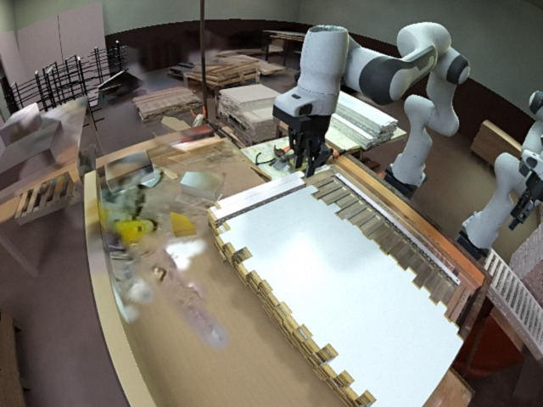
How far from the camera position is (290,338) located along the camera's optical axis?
13.96 inches

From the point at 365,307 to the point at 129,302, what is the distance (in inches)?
16.88

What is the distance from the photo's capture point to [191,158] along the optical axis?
0.715 m

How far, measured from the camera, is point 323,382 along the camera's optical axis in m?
0.311

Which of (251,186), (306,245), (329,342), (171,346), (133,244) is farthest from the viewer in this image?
(251,186)

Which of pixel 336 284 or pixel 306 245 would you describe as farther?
pixel 306 245

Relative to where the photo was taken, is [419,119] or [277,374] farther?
[419,119]

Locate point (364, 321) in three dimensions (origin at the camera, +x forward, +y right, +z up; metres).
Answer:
(0.333, 0.149, -0.190)

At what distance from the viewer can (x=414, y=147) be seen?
885 mm

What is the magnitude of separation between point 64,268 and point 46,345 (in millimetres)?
644

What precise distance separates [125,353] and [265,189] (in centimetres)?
43.2

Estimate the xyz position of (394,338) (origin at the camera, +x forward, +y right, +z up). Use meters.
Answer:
(0.309, 0.200, -0.219)

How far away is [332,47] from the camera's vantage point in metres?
0.349

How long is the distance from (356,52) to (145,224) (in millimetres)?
594

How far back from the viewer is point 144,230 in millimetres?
503

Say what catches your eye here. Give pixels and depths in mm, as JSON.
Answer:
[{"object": "white slat", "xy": [282, 181], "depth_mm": 563}, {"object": "white side rail", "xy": [385, 216], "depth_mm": 833}]

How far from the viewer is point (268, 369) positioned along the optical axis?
326 mm

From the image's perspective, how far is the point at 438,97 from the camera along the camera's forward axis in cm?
66.7
